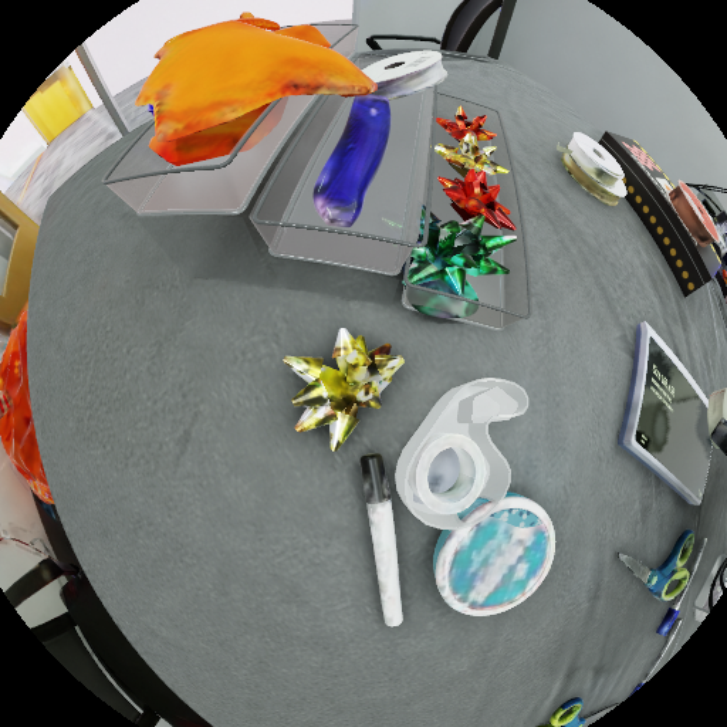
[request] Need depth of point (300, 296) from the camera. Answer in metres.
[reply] I'd estimate 0.179 m.
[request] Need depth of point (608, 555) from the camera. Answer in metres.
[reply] Point (608, 555) sits about 0.143 m away.
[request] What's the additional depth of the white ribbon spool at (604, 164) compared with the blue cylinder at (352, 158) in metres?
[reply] The white ribbon spool at (604, 164) sits 0.051 m further back.
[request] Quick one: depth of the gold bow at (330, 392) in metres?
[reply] Somewhere near 0.151 m.
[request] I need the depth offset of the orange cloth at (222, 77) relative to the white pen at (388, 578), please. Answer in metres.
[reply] Approximately -0.057 m.
